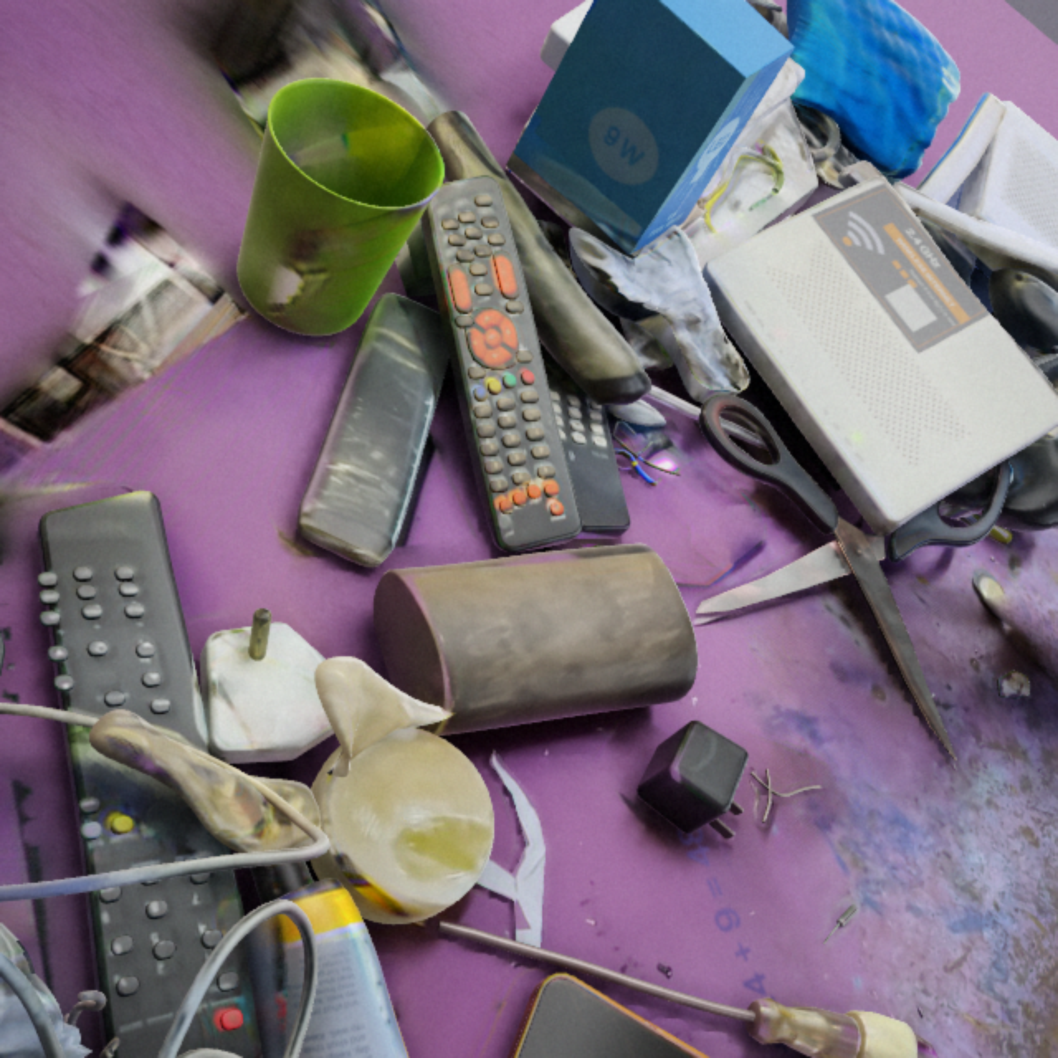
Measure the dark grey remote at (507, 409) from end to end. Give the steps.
Physical span ≈ 18.1 cm
Edge pixels: (453, 182), (540, 548)
Apparent span = sqrt((540 - 453)^2 + (548 - 182)^2) = 376 px
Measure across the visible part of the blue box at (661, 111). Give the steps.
Physical span ≈ 9.8 cm
Edge pixels: (566, 51), (727, 153)
Apparent span = sqrt((727 - 566)^2 + (153 - 51)^2) = 191 px
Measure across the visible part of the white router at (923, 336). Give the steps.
Physical span ≈ 17.6 cm
Edge pixels: (829, 198), (1006, 457)
Apparent span = sqrt((1006 - 829)^2 + (457 - 198)^2) = 314 px
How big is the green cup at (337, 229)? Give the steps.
Physical span ≈ 10.8 cm
Edge pixels: (317, 335), (366, 87)
Apparent span = sqrt((366 - 317)^2 + (335 - 87)^2) = 253 px
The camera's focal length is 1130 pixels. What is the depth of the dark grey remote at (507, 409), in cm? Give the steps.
Distance from the camera = focal length * physical span / apparent span = 1130 * 18.1 / 376 = 54.4 cm
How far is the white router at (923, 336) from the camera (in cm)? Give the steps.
Distance from the camera = focal length * physical span / apparent span = 1130 * 17.6 / 314 = 63.3 cm
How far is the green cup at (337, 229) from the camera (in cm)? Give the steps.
Distance from the camera = focal length * physical span / apparent span = 1130 * 10.8 / 253 = 48.2 cm
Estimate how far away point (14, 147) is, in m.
0.502
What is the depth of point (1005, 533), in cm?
65.7
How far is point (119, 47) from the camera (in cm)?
56.7
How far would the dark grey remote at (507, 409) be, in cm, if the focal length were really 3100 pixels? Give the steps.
Distance from the camera = focal length * physical span / apparent span = 3100 * 18.1 / 376 = 149.2 cm
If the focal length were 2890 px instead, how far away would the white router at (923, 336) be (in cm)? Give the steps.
Distance from the camera = focal length * physical span / apparent span = 2890 * 17.6 / 314 = 162.0 cm
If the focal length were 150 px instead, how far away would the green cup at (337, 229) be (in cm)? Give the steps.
Distance from the camera = focal length * physical span / apparent span = 150 * 10.8 / 253 = 6.4 cm
